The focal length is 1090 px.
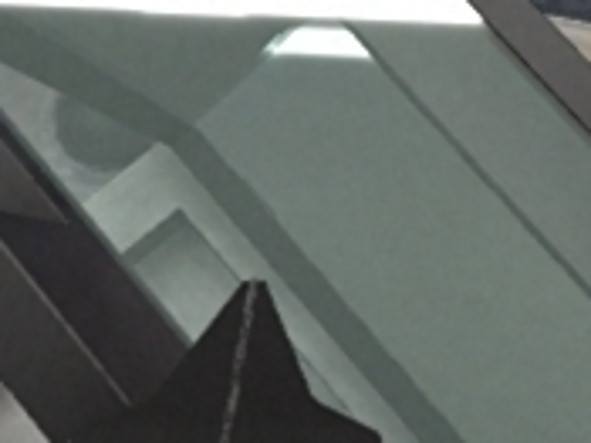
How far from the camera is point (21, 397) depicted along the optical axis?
0.110m

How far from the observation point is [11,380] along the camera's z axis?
110 mm

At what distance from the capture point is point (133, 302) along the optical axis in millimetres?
135

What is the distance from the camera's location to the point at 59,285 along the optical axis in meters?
0.116

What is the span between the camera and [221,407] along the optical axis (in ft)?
0.293

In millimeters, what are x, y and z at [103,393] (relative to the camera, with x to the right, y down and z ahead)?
(-19, 17, 108)

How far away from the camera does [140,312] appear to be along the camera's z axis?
0.135 meters

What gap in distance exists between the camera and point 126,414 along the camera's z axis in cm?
8.8

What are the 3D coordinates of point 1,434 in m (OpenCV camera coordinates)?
(-0.098, 0.071, 0.366)

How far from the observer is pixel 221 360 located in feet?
0.321

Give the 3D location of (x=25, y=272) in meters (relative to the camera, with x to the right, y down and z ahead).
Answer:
(-0.027, 0.005, 0.111)

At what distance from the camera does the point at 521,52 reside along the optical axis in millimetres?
135
